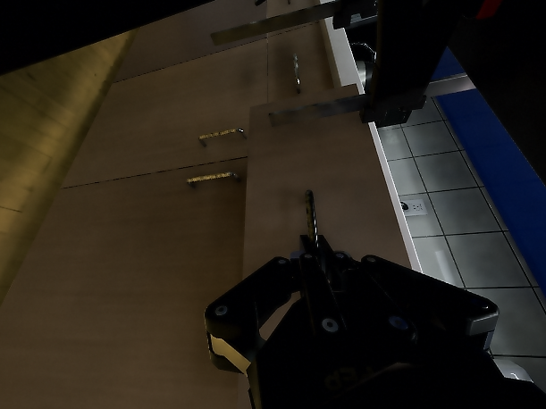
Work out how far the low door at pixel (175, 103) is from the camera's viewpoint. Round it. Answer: Depth: 54 centimeters.
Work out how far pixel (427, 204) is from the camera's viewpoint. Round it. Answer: Depth: 81 centimeters.
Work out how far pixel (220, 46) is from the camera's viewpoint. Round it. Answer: Depth: 60 centimeters.
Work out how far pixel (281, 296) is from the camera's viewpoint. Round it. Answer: Depth: 12 centimeters.
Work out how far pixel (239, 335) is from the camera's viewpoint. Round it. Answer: Depth: 7 centimeters.
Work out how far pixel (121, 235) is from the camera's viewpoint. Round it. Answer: Depth: 39 centimeters.
